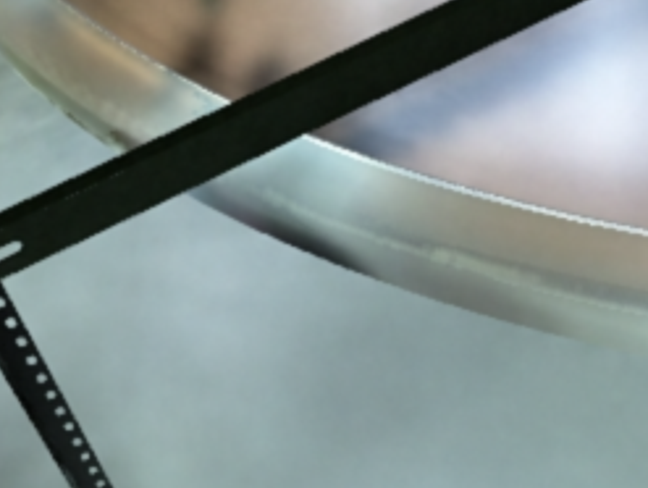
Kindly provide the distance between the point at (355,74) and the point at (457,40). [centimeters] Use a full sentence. Measured point to point, the point at (355,74) and the point at (457,40) are 3.8 centimeters apart.
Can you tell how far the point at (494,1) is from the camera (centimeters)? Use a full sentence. From where the picture was taken, the point at (494,1) is about 43.9 centimeters away.
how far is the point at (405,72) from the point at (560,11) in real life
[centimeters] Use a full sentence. Measured point to point, the point at (560,11) and the point at (405,72) are 6.0 centimeters apart.
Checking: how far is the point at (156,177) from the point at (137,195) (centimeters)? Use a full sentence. The Euclidean distance from the point at (156,177) to the point at (137,195) measures 0.9 centimeters.
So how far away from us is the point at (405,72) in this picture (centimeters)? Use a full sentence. Judging by eye, the point at (405,72) is 44.5 centimeters from the camera.
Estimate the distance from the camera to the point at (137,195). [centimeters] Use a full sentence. The distance from the camera to the point at (137,195) is 42.9 centimeters.
